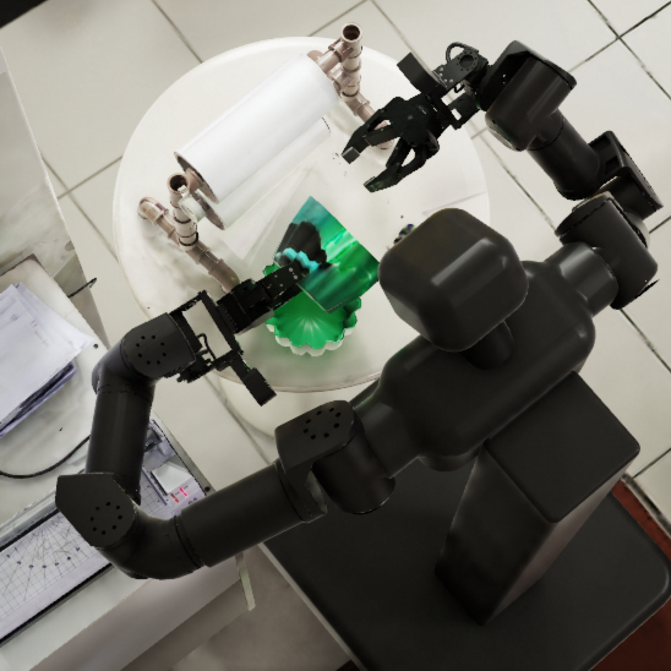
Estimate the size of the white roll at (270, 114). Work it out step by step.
True span ≈ 23.9 cm
Edges: (199, 174), (323, 71)
Span in the image = √((323 - 199)² + (174 - 71)²) = 161 px
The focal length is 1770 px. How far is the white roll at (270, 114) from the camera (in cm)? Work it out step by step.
Distance = focal length · true span / span in the image = 1770 · 23.9 / 161 = 262.8 cm
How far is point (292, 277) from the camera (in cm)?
244.0
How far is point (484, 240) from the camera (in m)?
2.149
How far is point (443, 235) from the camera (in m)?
2.179
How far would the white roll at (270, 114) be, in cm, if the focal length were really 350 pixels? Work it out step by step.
Distance = focal length · true span / span in the image = 350 · 23.9 / 161 = 52.0 cm
